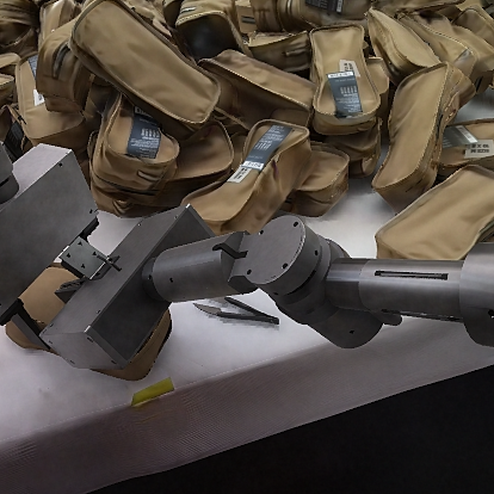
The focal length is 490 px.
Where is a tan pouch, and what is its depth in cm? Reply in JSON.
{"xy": [411, 106], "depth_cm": 67.1}
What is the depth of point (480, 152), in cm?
65.0
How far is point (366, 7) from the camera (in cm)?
84.3
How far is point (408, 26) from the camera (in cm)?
82.2
